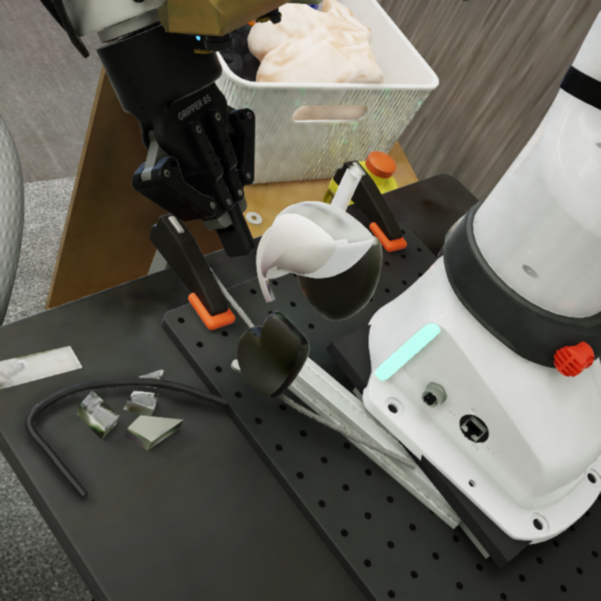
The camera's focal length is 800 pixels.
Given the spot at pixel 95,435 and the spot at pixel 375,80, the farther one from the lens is the spot at pixel 375,80.
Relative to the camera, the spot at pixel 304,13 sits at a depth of ninety-one centimetres.
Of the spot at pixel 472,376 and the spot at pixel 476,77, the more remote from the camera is the spot at pixel 476,77.
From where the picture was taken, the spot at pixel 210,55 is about fifty-four centimetres away.
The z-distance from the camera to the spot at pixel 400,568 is fifty-six centimetres.
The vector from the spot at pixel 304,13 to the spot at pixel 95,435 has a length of fifty-eight centimetres.
